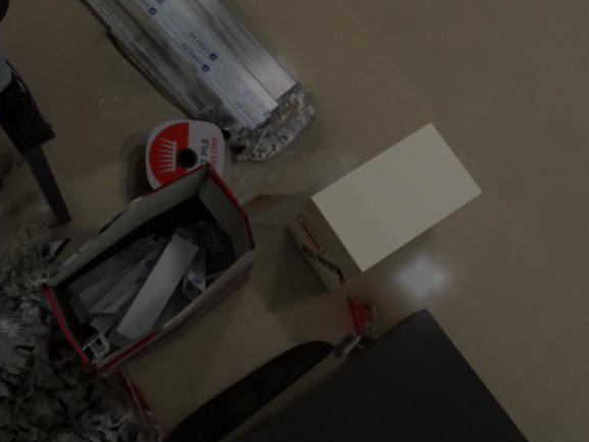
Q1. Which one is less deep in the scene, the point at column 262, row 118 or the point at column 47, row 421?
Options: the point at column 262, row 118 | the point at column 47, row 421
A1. the point at column 47, row 421

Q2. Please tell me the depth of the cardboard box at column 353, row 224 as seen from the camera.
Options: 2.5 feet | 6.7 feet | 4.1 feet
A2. 6.7 feet

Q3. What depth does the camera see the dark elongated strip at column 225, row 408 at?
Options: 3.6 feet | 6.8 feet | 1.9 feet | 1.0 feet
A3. 6.8 feet

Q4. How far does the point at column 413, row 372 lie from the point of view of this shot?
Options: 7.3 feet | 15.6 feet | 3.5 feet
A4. 7.3 feet

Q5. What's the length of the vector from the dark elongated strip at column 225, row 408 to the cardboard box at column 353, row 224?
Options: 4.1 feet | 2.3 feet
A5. 2.3 feet

